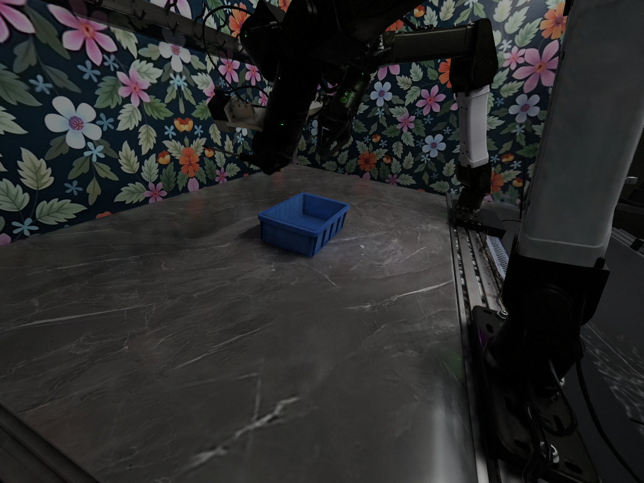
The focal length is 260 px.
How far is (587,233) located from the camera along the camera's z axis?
0.201 m

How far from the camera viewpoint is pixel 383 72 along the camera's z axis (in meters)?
1.011

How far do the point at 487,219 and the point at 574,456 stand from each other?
26.24 inches

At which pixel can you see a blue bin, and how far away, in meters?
(305, 231), 0.466 meters

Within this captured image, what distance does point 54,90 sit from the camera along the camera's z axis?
45.4 cm

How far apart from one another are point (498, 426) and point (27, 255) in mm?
662

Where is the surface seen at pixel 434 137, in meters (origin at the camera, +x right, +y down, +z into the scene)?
(0.456, -0.420, 1.038)

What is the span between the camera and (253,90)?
36.35 inches

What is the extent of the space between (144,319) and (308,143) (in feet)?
3.573

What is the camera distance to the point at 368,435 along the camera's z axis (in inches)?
9.37

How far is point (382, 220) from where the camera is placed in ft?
2.367

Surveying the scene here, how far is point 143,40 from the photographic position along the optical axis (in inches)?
22.07

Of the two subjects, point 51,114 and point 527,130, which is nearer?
point 51,114

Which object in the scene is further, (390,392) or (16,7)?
(16,7)

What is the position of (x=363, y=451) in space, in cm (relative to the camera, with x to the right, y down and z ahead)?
(3.7, 18.5, 22.7)

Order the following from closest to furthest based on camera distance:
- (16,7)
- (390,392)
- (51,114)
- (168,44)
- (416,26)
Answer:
(390,392) < (16,7) < (51,114) < (416,26) < (168,44)

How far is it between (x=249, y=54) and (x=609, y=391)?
0.601 metres

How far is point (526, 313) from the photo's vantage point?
225 millimetres
